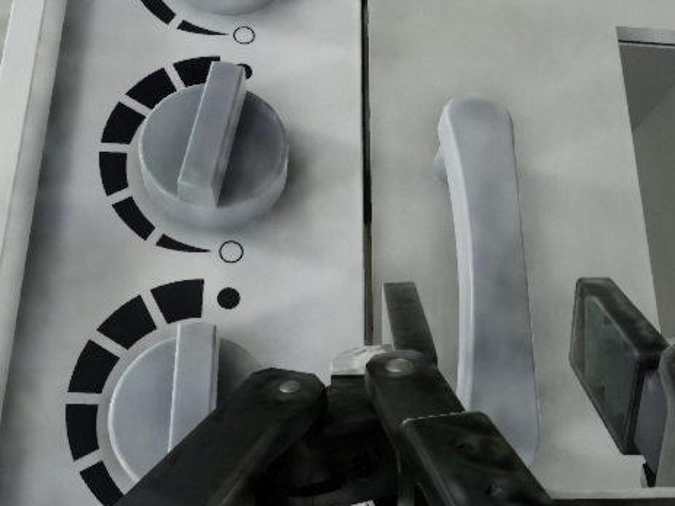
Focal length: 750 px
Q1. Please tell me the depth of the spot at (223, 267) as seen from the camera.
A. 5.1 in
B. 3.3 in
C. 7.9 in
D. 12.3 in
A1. C

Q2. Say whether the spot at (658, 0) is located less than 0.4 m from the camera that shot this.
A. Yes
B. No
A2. A

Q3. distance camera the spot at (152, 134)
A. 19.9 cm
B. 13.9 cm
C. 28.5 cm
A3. A

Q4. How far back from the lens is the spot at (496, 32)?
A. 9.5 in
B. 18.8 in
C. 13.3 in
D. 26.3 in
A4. A

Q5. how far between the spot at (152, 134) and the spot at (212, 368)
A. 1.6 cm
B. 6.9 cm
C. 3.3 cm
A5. B

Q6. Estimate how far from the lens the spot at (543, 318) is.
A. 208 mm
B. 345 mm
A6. A

